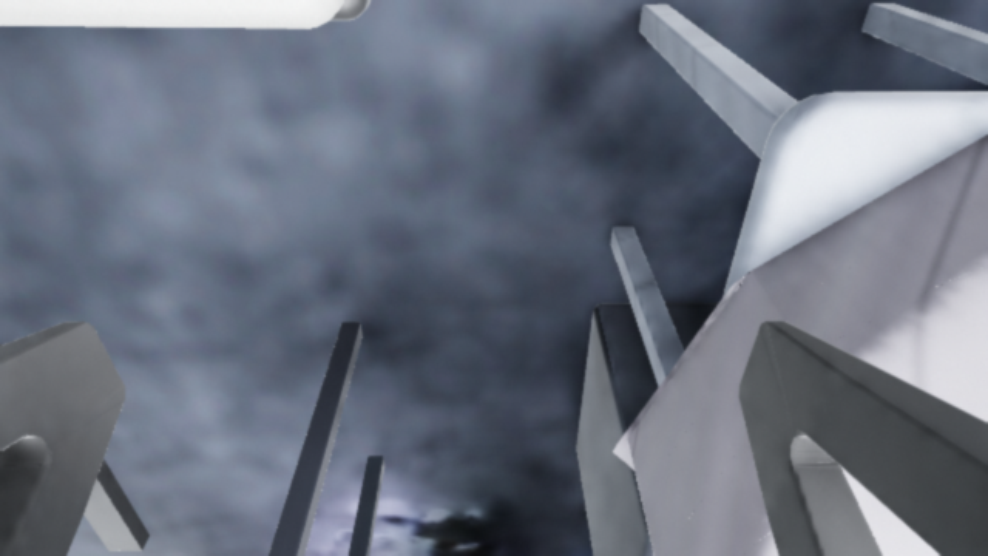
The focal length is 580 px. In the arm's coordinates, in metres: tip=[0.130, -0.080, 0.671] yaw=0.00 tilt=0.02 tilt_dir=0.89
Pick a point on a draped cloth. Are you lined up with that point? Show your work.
Draped cloth: at (843, 241)
Where the gripper would land: above the image
Offset right in the image ≈ 0.211 m
Offset up in the image ≈ -0.119 m
Image right, in the arm's axes = (cos(yaw), sin(yaw)) = (cos(0.00), sin(0.00)) = (1.000, 0.000)
Image up, in the arm's axes = (-sin(yaw), cos(yaw)) = (0.000, 1.000)
Move = offset right * image right + offset up * image up = 0.211 * (1.000, 0.000) + (-0.119) * (0.000, 1.000) = (0.211, -0.119) m
Target = tip + move = (0.130, -0.080) + (0.211, -0.119) = (0.341, -0.199) m
Distance to move = sqrt(0.211^2 + (-0.119)^2) = 0.242 m
Lined up (within 0.02 m)? 0.242 >= 0.02, so no
